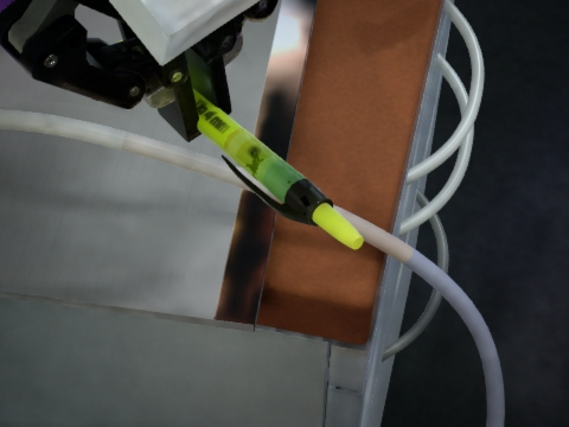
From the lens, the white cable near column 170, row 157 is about 61.0 cm away.
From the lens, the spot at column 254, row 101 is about 68.7 cm away.
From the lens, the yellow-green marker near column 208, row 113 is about 53.2 cm away.
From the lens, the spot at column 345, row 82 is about 70.4 cm away.
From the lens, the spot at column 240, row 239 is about 63.5 cm away.
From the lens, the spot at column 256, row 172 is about 51.0 cm away.
